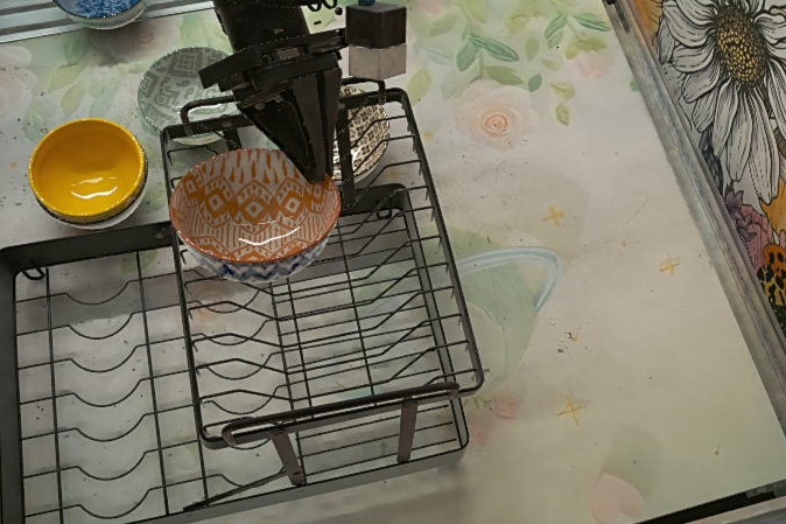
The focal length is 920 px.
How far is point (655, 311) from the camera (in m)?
0.97
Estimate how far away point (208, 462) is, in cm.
87.3
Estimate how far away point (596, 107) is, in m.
1.08
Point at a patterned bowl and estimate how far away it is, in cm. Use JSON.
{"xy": [286, 223], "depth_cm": 69.0}
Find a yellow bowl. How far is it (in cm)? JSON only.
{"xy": [110, 161], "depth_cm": 97.2}
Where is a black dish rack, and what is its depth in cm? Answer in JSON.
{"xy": [4, 325], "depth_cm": 86.5}
